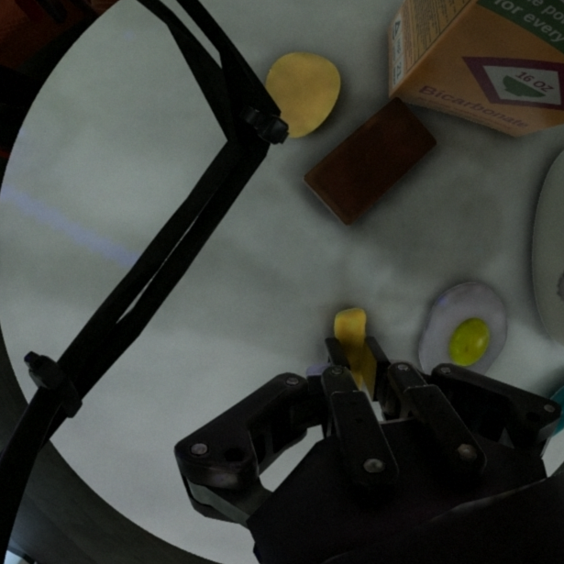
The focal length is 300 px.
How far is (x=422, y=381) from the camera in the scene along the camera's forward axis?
4.00 inches

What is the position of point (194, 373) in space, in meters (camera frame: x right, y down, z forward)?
(-0.052, 0.055, 0.171)

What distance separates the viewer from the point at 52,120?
0.139 meters

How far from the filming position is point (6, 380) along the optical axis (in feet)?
3.413

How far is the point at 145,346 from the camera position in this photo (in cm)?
16.8

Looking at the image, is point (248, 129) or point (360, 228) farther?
point (360, 228)

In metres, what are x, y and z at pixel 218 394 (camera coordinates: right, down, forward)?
(-0.039, 0.069, 0.174)

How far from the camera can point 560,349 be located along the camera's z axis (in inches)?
6.48

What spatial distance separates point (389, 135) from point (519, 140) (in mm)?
99

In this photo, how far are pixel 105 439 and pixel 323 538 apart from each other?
215mm

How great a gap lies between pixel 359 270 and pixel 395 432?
9.2 centimetres

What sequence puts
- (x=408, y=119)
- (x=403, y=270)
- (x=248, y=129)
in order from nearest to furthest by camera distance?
(x=248, y=129)
(x=408, y=119)
(x=403, y=270)

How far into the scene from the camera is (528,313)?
0.521 feet

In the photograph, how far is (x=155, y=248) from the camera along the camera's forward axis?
57 mm

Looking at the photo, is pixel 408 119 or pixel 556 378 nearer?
pixel 408 119

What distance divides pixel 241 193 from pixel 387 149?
0.250 feet

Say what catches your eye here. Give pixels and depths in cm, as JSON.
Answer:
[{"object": "toy fried egg", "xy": [479, 341], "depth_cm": 15.2}, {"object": "brown bar", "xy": [365, 164], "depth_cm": 13.4}]

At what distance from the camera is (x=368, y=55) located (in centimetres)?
13.1
